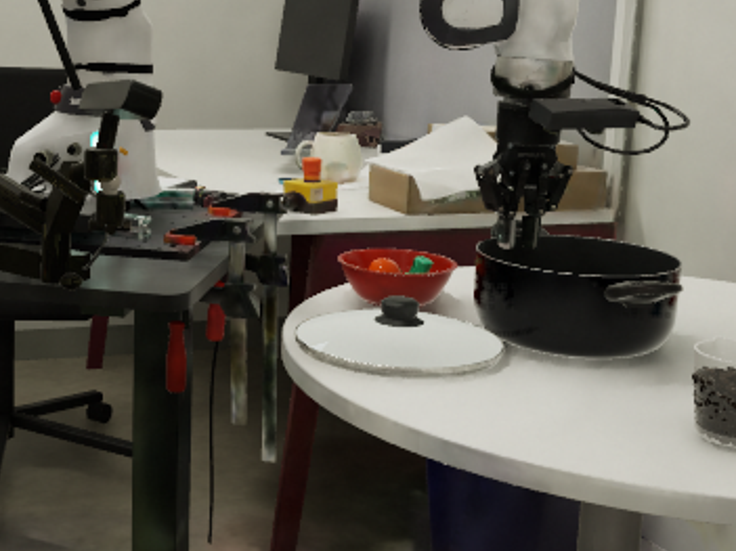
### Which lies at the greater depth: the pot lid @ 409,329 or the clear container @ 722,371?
The pot lid.

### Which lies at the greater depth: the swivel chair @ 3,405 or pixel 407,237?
The swivel chair @ 3,405.

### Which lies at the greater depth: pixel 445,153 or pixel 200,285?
Pixel 445,153.

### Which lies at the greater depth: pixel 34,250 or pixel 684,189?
Pixel 684,189.

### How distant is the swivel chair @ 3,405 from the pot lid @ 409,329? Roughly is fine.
1.7 m.

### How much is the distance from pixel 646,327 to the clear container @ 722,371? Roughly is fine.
0.3 m.

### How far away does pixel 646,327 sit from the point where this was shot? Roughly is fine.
1.4 m.

